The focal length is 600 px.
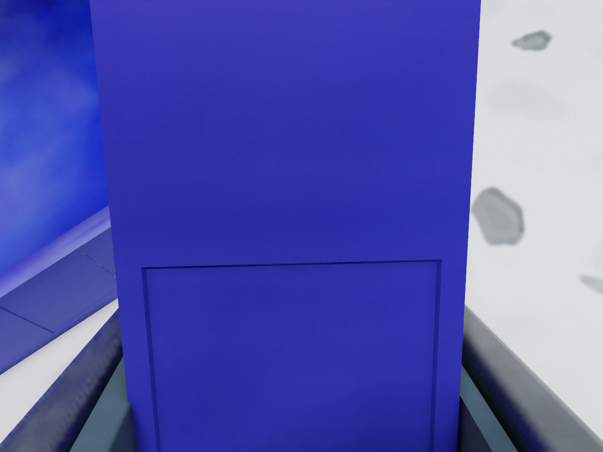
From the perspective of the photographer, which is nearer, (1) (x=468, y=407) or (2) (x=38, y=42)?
(1) (x=468, y=407)

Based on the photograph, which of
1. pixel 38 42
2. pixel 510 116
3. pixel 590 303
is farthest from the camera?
pixel 38 42

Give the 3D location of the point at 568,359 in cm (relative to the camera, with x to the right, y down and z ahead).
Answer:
(6.7, 3.3, 14.9)

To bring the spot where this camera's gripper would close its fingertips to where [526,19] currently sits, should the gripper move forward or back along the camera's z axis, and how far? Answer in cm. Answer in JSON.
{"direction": "forward", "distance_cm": 11.6}

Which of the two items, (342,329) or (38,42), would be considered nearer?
(342,329)

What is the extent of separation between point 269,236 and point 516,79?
0.161 metres

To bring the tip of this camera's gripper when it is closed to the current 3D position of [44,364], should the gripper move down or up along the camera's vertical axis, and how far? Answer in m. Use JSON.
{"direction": "down", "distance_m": 0.021}

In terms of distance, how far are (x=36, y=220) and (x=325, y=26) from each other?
0.171 m

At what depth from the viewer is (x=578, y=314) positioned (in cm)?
15.3

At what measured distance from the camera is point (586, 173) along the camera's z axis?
16.9cm

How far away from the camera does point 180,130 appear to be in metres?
0.047

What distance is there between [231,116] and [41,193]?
16.9cm

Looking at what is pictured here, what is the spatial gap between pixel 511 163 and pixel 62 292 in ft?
0.438

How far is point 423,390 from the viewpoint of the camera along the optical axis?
5.4cm

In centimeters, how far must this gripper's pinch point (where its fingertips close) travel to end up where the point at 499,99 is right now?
13.6

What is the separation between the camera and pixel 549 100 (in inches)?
7.14

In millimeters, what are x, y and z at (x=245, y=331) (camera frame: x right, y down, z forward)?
(-5, 9, 52)

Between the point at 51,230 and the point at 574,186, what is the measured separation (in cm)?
15.8

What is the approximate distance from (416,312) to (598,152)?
143mm

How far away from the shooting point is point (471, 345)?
6.2cm

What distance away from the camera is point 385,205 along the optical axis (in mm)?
49

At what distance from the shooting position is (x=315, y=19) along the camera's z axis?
0.046m

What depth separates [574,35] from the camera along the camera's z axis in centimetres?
18.9

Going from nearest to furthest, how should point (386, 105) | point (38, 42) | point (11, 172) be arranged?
point (386, 105) → point (11, 172) → point (38, 42)

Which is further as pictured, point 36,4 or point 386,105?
point 36,4

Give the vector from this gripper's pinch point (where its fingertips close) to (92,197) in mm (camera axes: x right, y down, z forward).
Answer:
(-66, -29, 111)

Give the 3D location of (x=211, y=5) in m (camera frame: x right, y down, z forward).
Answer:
(-0.007, -0.017, 0.045)
